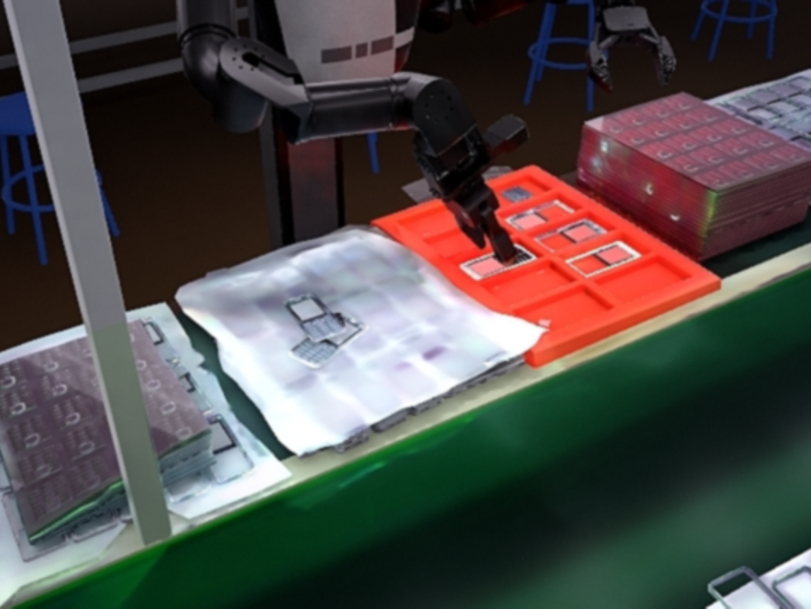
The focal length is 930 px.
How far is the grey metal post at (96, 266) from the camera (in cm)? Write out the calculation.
True size ≈ 4.3 cm
Endpoints: (72, 273), (115, 262)
Size in pixels = √((115 - 72)² + (273 - 262)²) = 44 px
Depth = focal length × true size / size in pixels = 930 × 4.3 / 44 = 90.9 cm
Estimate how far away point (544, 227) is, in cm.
165.2
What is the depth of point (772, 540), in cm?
111.0
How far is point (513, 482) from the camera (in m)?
1.201
